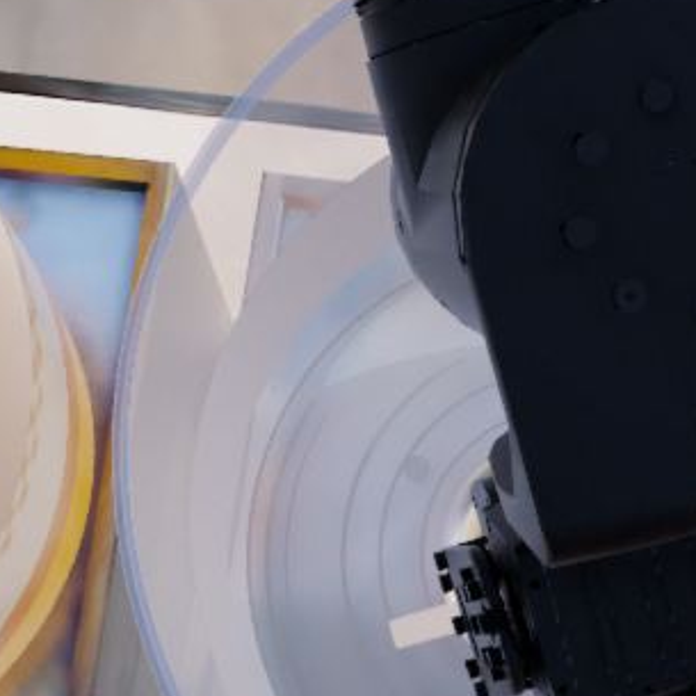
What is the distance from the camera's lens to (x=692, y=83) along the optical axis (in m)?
0.268

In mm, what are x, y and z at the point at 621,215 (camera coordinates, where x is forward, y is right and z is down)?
(269, 48, -23)

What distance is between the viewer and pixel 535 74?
0.874 ft

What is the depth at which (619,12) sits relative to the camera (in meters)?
0.265

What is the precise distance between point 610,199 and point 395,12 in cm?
7.4

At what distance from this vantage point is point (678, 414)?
10.80 inches

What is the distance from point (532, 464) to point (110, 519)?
0.412 m

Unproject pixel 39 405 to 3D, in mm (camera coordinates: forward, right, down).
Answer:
(530, -108, 20)

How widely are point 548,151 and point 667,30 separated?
0.029 meters

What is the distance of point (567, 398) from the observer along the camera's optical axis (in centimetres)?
27.5

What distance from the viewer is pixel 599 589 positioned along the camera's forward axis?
0.332 m

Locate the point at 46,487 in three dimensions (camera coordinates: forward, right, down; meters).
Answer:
(0.556, -0.110, 0.051)

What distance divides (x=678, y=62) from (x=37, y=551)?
1.214 feet

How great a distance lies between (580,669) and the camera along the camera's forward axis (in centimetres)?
33.4

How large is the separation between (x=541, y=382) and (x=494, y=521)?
87 millimetres

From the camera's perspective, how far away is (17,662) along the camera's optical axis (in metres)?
0.660

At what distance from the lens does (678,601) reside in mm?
334
